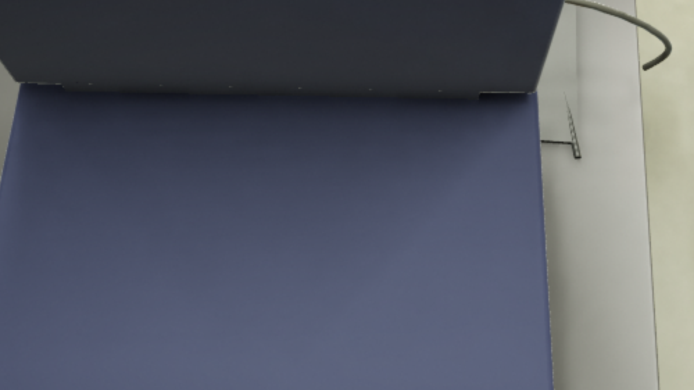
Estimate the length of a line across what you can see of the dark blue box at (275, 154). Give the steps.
Physical size ~ 33.1 cm
Edge pixels: (6, 149), (541, 160)
Size in the image = sqrt((541 - 6)**2 + (160 - 149)**2) = 535 px
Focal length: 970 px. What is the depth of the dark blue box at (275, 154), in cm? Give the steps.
Depth = focal length * physical size / size in the image = 970 * 33.1 / 535 = 60.0 cm
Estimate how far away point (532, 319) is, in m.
0.558
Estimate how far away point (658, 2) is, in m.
1.868
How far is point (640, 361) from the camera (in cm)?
67.0
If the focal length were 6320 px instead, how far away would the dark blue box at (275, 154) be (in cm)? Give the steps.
Depth = focal length * physical size / size in the image = 6320 * 33.1 / 535 = 391.0 cm
